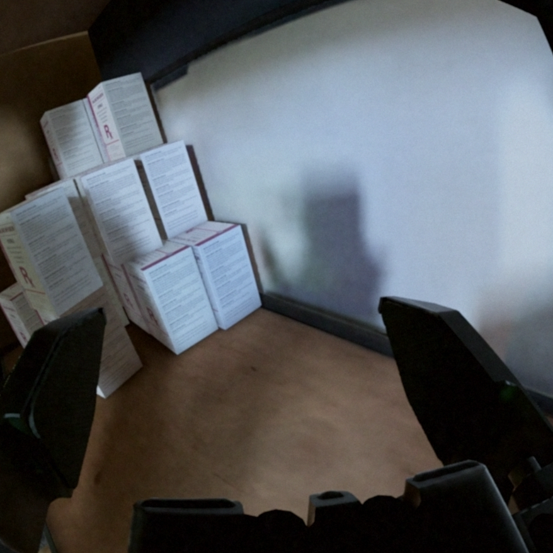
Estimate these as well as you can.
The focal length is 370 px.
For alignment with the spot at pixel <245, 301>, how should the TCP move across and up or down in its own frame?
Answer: 1.2 inches to the right, 7.1 inches down.
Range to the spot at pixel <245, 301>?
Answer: 18.1 inches.
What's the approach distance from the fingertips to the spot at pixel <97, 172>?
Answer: 12.0 inches.
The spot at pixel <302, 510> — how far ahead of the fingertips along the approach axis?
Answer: 0.9 inches.
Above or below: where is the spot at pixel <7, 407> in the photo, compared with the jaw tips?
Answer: Below.
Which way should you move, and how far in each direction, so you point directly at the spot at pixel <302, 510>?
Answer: 1.9 inches to the right, 7.1 inches down.
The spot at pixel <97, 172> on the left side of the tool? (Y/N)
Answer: Y.
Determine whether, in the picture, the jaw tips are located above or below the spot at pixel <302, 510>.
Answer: Above.
